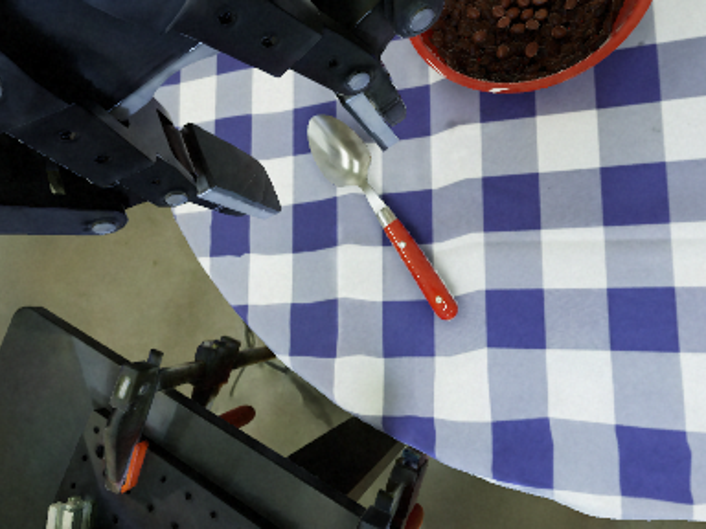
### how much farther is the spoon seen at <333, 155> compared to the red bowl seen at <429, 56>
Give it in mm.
72mm.

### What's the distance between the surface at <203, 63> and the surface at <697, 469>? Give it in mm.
513mm.

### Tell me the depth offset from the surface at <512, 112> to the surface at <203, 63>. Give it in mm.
110mm.

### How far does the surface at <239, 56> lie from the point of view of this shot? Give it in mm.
79mm.

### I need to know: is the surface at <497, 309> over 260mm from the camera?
Yes.

